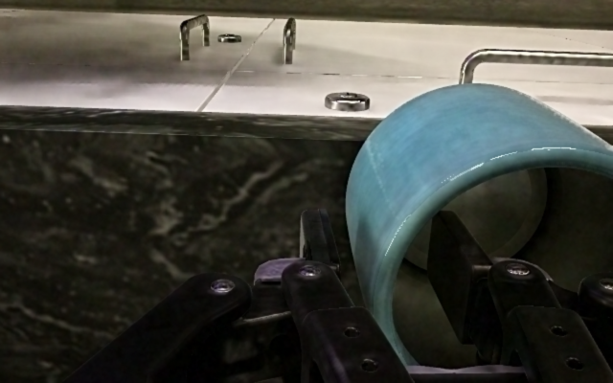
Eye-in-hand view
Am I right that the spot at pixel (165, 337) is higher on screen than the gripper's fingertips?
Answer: No.
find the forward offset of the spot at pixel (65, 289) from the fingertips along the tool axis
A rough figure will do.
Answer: 6cm.
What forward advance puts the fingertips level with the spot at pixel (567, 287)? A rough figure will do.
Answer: 1cm.
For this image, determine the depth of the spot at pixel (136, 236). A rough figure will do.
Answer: 23cm.
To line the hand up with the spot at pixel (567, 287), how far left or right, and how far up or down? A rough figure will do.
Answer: 7cm to the right / 2cm down.
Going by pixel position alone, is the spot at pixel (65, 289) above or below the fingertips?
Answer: Below.
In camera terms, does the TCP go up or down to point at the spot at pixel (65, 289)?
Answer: Down.
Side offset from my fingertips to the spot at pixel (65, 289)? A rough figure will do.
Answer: 12cm to the left.
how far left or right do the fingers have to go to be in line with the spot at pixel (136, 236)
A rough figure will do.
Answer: 9cm to the left.
